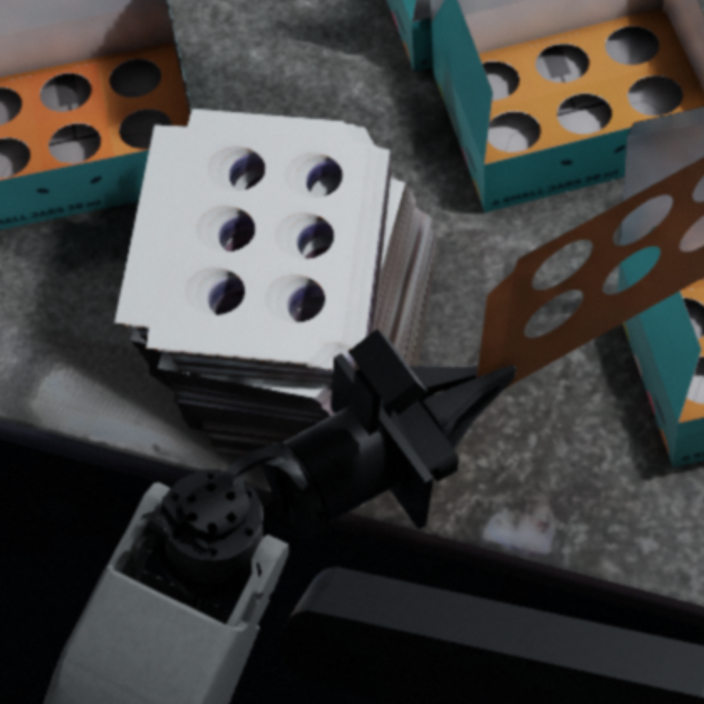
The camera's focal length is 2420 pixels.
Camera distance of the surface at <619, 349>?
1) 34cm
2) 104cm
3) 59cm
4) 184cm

4)

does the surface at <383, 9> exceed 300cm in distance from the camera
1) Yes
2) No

2)

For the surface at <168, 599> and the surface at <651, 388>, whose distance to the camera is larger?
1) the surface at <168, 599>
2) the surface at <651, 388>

2)

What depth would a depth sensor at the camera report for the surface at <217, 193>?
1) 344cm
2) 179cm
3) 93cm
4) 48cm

2)

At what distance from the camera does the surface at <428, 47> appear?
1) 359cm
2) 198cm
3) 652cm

2)

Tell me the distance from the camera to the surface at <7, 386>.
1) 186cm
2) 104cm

1)

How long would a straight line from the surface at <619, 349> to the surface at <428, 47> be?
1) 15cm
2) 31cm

2)

